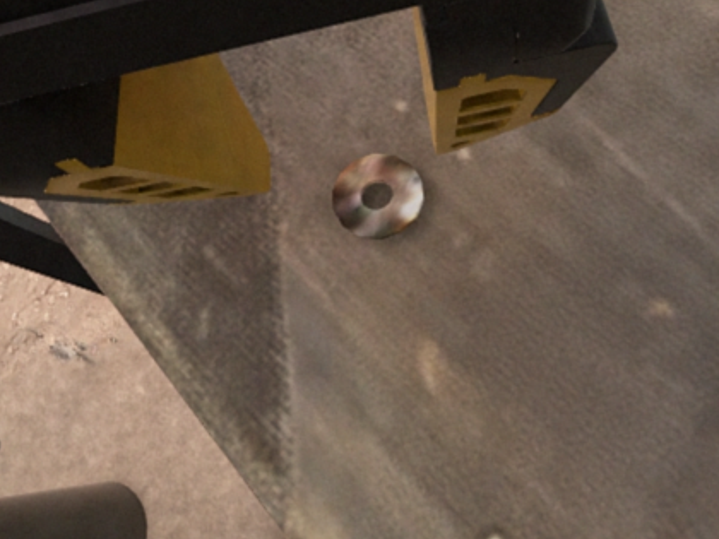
[request] I need the actual distance from point x=346, y=177 to the flat washer seen at x=362, y=175, not the on-screen one.
[reply] Around 0.5 cm.
[request] How far is it from point x=137, y=526 over to point x=16, y=129?
[reply] About 115.1 cm, straight-line.
[request] Please compare point x=516, y=108 and the flat washer seen at x=362, y=175 and say which is nearer to the camera.
[reply] Point x=516, y=108 is closer to the camera.
[request] What's the depth of point x=53, y=500 in this frame?
[reply] It's about 92.5 cm away.
[request] point x=367, y=219 further from lens than point x=137, y=526
[reply] no
[request] Ranking point x=350, y=195 and point x=16, y=129 by distance from the camera, which comes out farther?
[reply] Point x=350, y=195, by depth.
